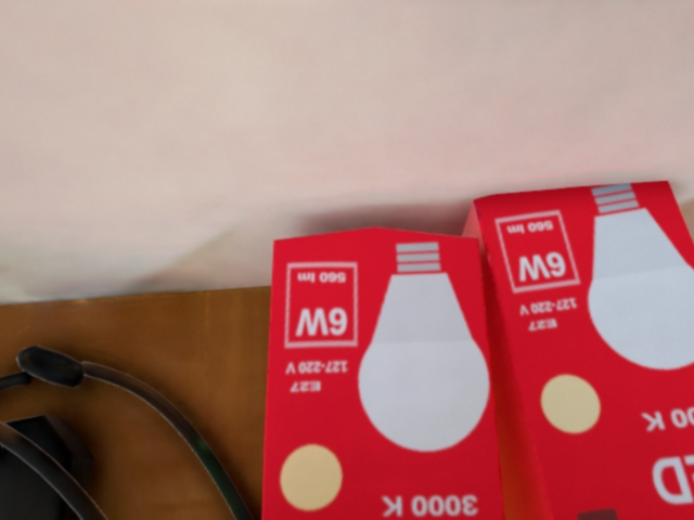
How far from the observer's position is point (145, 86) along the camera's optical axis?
0.110 metres

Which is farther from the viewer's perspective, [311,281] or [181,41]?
[311,281]

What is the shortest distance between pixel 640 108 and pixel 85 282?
7.10 inches

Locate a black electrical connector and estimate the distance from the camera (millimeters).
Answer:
(53,454), 178 millimeters

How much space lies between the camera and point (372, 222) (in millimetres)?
170

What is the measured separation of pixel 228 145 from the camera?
129 mm

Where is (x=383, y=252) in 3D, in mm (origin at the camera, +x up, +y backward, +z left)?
(2, -152, -10)

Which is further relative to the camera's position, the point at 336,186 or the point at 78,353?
the point at 78,353

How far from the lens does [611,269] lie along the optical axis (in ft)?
0.482

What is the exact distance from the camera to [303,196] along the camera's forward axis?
15.3 centimetres

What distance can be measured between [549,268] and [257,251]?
0.298ft

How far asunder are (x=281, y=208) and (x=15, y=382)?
115mm

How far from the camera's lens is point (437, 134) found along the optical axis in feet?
0.425

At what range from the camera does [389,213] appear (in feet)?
0.541

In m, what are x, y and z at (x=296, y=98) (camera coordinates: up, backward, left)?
(0.033, -0.115, 0.010)

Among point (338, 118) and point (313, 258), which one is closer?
point (338, 118)

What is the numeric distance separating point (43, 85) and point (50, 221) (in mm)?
60

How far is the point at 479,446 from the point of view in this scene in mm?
132
